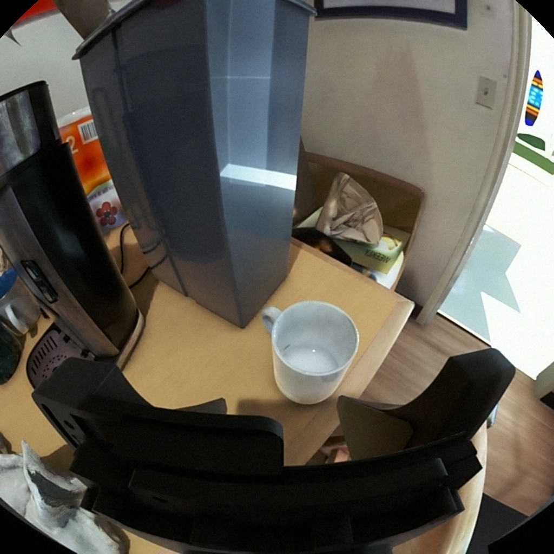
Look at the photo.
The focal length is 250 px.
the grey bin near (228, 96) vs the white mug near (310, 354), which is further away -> the white mug
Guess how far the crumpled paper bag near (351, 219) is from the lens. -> 85.6cm
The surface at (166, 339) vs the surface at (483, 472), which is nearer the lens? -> the surface at (483, 472)
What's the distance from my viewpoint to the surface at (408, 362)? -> 106.2cm
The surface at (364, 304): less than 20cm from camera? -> no
